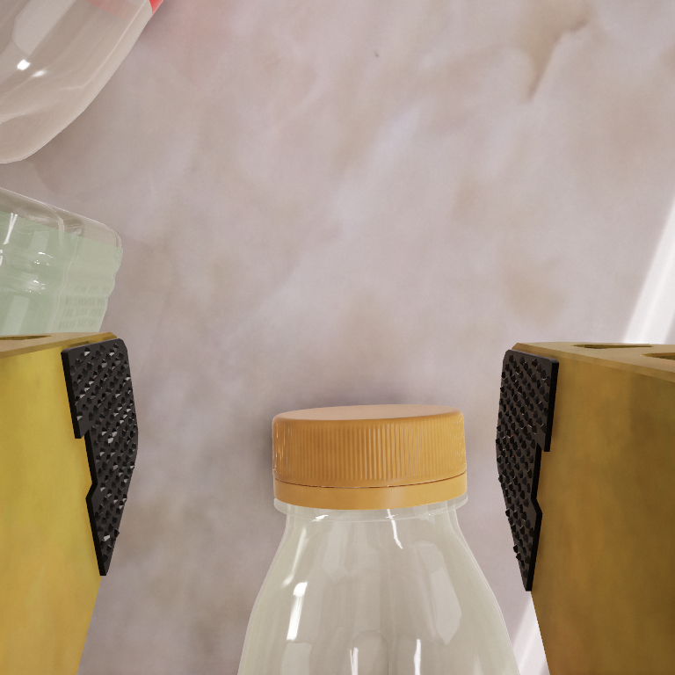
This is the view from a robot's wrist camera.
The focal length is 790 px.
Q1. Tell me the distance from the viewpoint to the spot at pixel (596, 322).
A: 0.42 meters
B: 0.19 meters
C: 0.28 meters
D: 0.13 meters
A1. B

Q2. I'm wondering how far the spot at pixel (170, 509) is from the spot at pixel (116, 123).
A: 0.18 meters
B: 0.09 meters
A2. B

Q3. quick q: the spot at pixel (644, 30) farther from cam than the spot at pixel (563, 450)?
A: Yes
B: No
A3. A

